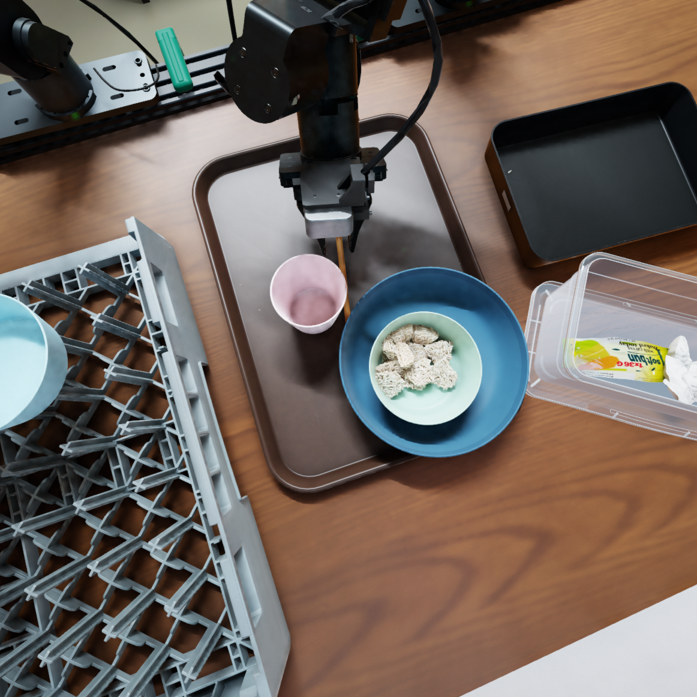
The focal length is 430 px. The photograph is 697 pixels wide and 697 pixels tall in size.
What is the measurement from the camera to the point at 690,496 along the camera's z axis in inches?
19.32

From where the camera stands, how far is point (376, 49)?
1.846 ft

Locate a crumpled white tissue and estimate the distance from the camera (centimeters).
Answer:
(685, 372), 46.9 centimeters

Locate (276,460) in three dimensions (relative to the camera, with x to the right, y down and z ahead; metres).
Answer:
(-0.077, 0.120, 0.474)

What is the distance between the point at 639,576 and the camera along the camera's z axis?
477mm

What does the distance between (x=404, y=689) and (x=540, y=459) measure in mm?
279

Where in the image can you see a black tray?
(608, 197)

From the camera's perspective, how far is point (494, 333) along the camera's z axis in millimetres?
494

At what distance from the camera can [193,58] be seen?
0.541 m

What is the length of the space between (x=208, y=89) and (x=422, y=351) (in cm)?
42.0

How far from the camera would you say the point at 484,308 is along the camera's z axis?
1.605 ft

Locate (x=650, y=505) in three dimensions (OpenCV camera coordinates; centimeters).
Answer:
(34.3, 17.7, 48.8)

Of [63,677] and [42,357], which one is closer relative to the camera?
[42,357]

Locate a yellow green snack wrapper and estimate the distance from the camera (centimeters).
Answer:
[646, 366], 49.2 centimeters

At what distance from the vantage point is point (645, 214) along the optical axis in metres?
0.539

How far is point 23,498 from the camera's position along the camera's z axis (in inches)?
18.24

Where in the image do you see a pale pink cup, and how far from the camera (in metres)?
[303,305], 0.506 metres

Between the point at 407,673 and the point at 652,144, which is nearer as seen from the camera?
the point at 407,673

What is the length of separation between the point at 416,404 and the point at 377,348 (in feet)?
0.263

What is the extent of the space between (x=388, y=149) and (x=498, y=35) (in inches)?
16.37

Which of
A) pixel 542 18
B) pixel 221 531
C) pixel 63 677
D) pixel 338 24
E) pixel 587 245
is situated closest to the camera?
pixel 338 24
